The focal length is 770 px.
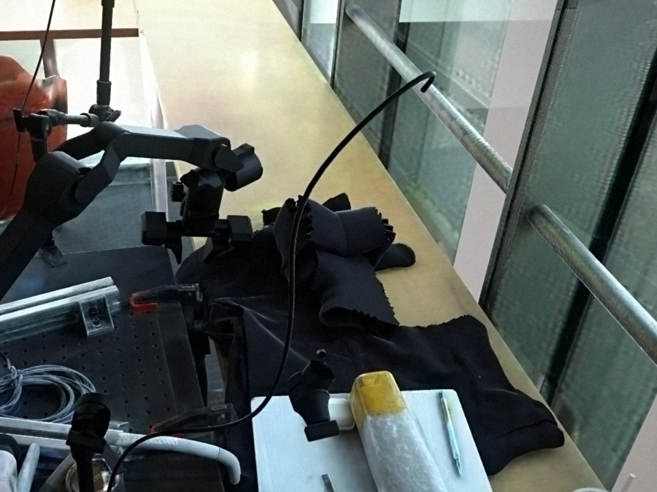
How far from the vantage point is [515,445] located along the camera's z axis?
3.412 feet

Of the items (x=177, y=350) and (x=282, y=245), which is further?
(x=282, y=245)

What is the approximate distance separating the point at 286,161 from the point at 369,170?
184 millimetres

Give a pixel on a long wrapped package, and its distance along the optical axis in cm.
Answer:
[395, 464], 93.9 cm

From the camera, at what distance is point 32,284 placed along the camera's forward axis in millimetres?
1216

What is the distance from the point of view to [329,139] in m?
1.810

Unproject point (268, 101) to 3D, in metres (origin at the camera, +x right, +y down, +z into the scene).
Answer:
(-0.152, -0.369, 1.961)

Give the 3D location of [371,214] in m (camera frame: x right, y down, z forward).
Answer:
(0.075, -0.056, 1.354)

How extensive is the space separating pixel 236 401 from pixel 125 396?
158mm

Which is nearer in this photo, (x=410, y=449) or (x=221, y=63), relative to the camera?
(x=410, y=449)

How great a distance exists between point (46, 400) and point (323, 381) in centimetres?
50.0

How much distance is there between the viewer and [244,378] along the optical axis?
3.643 ft

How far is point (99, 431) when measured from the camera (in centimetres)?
69.1

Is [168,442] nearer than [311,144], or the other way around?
[168,442]

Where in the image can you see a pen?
(451, 433)

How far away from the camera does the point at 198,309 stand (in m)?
1.285

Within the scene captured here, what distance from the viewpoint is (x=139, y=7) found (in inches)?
97.27

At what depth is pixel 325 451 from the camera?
1016mm

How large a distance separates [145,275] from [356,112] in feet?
3.976
